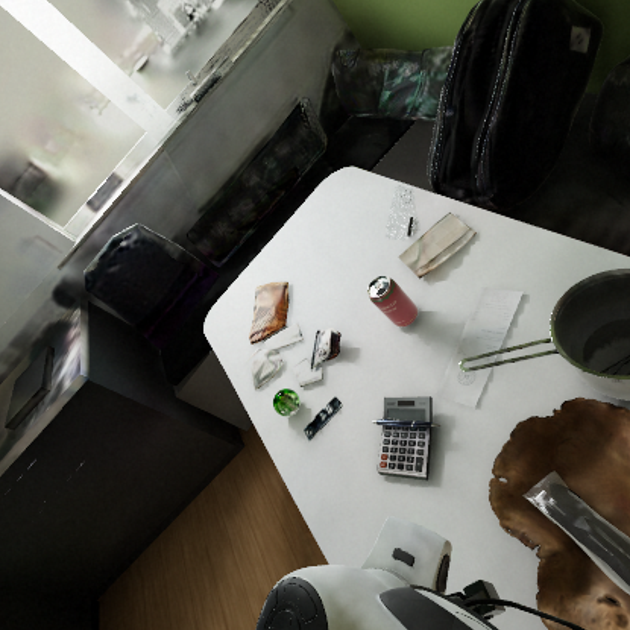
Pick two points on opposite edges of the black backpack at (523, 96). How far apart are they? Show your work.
Real span ≈ 34.1 cm
Edges: (447, 71), (574, 113)
Apparent span = sqrt((574 - 447)^2 + (113 - 71)^2) = 134 px
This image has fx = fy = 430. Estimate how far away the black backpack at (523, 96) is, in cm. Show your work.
Depth = focal length * real span / apparent span = 430 * 34.1 / 134 = 109.4 cm
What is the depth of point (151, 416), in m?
1.762
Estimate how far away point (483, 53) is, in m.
1.083
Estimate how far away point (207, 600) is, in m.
1.794
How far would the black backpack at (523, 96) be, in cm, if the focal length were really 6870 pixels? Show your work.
Depth = focal length * real span / apparent span = 6870 * 34.1 / 134 = 1748.3 cm
